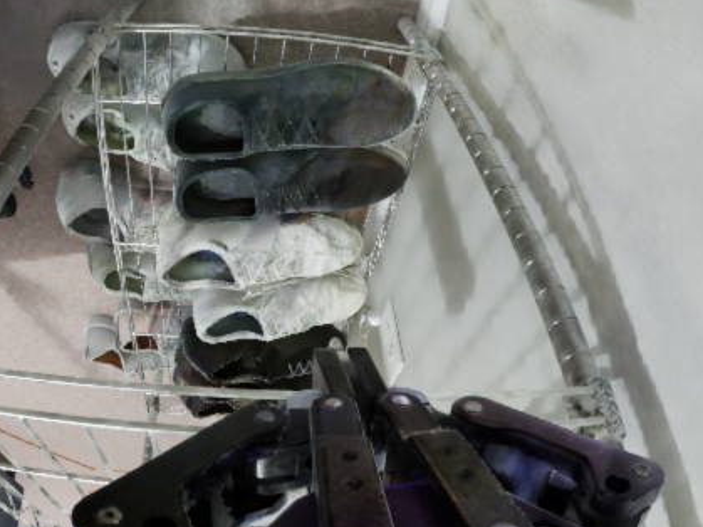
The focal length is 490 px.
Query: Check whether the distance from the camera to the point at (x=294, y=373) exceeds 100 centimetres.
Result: Nope
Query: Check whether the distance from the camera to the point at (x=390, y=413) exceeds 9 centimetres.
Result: Yep
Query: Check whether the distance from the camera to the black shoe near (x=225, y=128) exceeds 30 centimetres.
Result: Yep
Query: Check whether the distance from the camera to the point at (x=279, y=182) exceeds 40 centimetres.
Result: Yep
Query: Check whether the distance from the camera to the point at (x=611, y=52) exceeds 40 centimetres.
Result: Nope
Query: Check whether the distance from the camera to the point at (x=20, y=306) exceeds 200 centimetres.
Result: Nope
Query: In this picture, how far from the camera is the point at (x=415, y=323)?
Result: Approx. 66.0 centimetres
